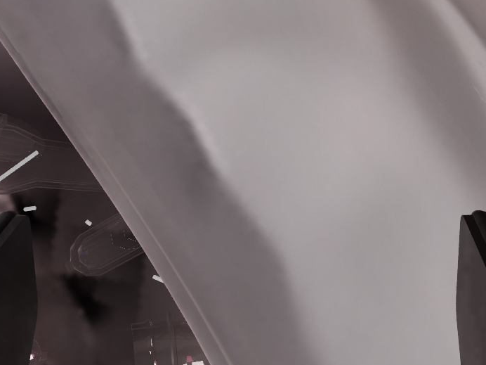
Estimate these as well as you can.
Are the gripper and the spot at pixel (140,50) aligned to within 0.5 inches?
no
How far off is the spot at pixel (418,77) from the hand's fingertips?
About 3.3 inches.
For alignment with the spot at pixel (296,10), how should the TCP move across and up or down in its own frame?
0.2 inches to the right and 0.6 inches up.
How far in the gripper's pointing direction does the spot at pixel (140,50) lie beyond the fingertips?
Close to 2.2 inches.
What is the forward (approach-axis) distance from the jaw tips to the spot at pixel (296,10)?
2.9 inches from the fingertips.
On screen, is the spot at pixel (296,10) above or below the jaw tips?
In the shot, the spot at pixel (296,10) is above the jaw tips.
